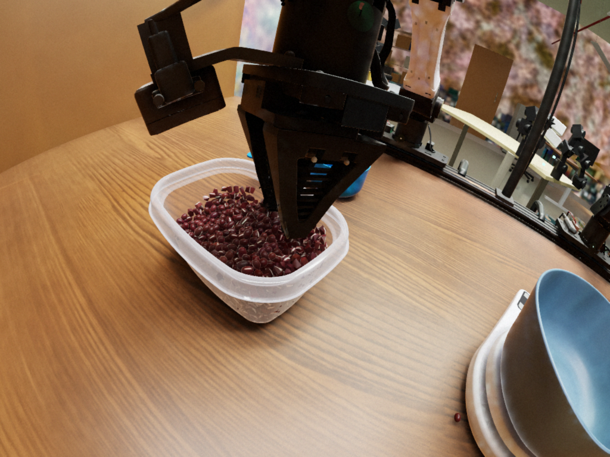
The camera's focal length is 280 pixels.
depth at the thin black cable at (560, 93): 32.9 cm
the spot at (567, 218) distance from lens: 42.4 cm
the clear plastic container at (213, 273) depth from viewpoint: 15.5 cm
closest between the spot at (606, 207) and the spot at (204, 454): The spot at (204, 454)
proximity winner the spot at (448, 384) vs the spot at (232, 409): The spot at (232, 409)
nearer to lens (the spot at (392, 419) / the spot at (211, 213)): The spot at (392, 419)
the thin black cable at (560, 93) → the clear plastic container at (213, 273) length: 65.2 cm
distance from the spot at (392, 419) to the spot at (211, 213): 23.5 cm
